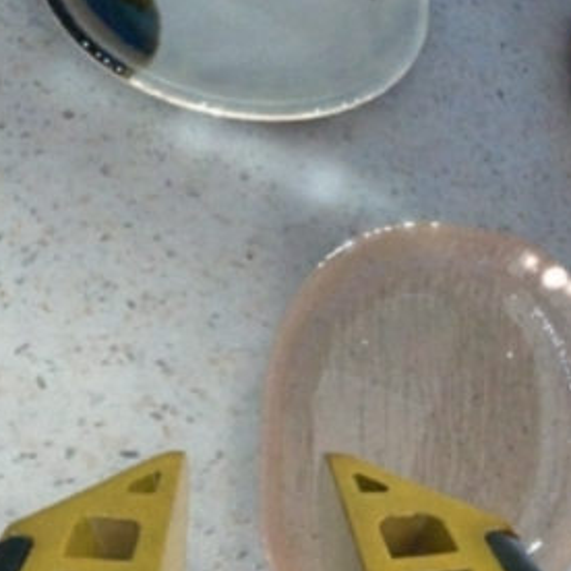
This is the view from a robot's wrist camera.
Question: How far does the point at (15, 389) lie from the point of view of this shot? No need to be exact.
Answer: 0.14 m.

Question: Are the camera and the point at (276, 294) less than 0.1 m apart? Write 1 for yes and 0 for no.
Answer: 0

Question: How far is the point at (36, 38) away from the point at (116, 429)? No need to be exact.
Answer: 0.14 m.

Question: How far back from the lens is the point at (116, 429)? No need to be exact.
Answer: 0.15 m.

